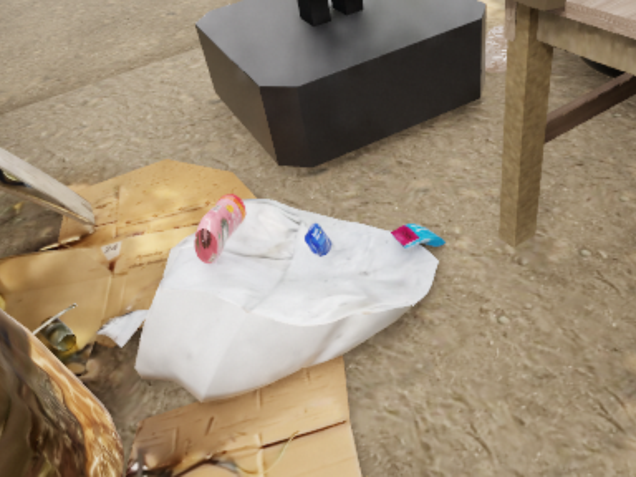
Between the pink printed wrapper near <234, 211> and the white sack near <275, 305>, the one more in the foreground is the white sack.
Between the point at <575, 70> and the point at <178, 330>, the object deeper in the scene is the point at <575, 70>.
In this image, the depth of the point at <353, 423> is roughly 94 centimetres.
